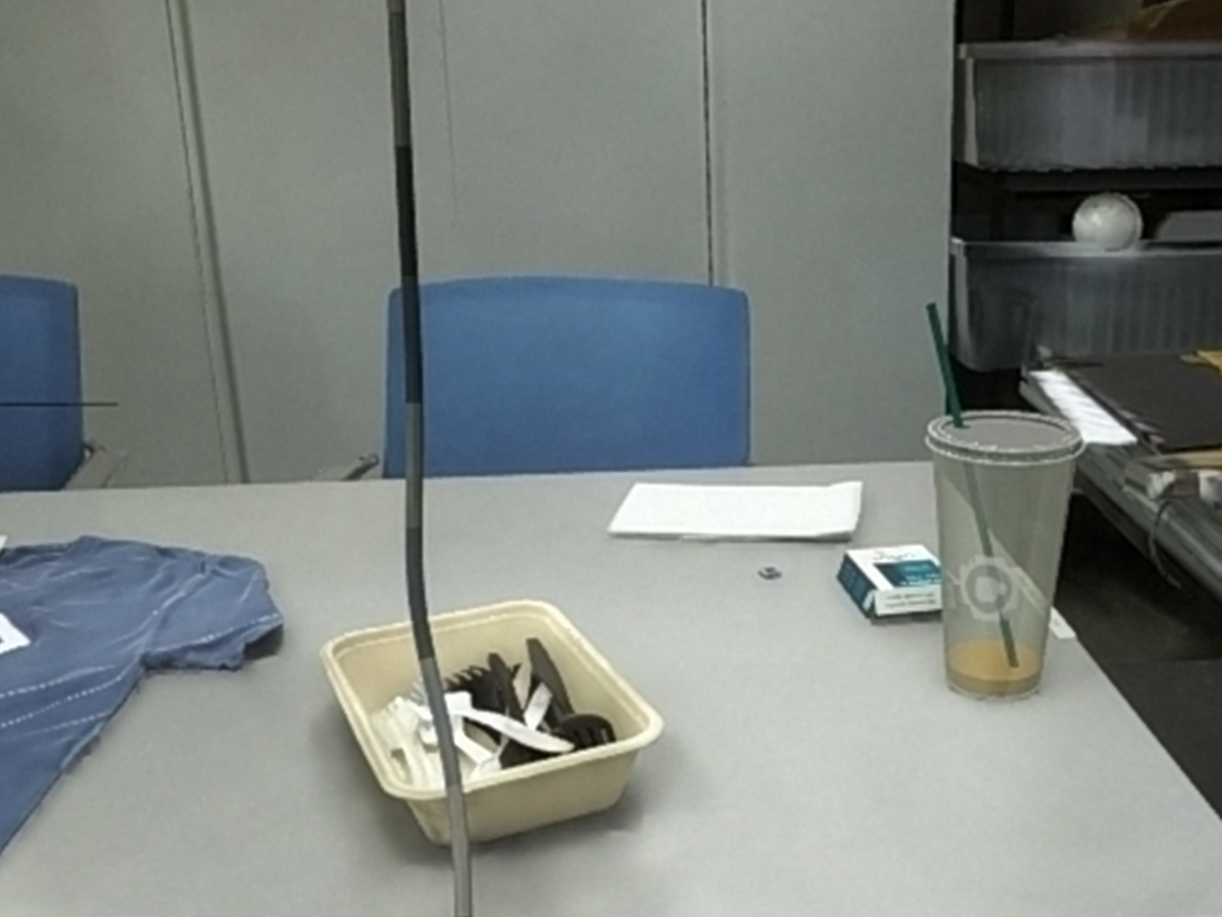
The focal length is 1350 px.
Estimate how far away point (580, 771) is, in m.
0.71
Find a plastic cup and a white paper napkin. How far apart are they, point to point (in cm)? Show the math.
Plastic cup: pixel (1003, 639), depth ≈ 84.9 cm
White paper napkin: pixel (829, 504), depth ≈ 121.9 cm
Offset in the image plane ≈ 10.6 cm
Depth offset = 121.9 - 84.9 = 37.0 cm
Total distance = sqrt(offset in the image plane^2 + depth offset^2) = sqrt(10.6^2 + 37.0^2) = 38.5 cm
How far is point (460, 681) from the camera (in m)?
0.84
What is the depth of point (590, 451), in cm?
159.5
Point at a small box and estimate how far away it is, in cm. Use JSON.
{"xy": [917, 583], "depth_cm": 99.9}
